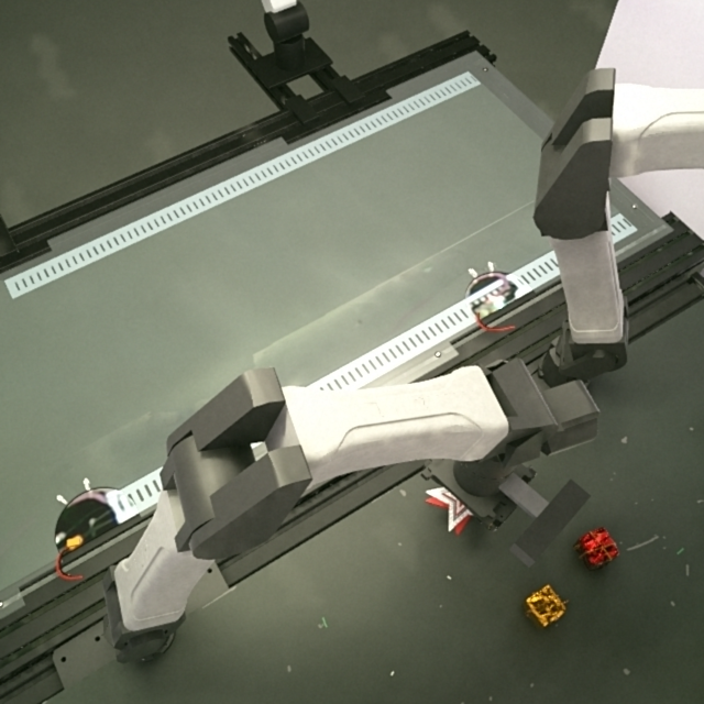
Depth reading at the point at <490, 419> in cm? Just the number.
56.4
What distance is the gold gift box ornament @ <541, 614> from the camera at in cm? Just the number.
78.4
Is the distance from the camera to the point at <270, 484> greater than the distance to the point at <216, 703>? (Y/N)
N.
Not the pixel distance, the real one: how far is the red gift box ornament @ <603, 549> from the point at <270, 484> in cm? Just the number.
50.3
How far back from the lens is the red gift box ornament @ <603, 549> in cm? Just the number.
81.6
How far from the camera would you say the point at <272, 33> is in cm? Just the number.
121.0
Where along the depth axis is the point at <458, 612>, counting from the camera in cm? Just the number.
81.9
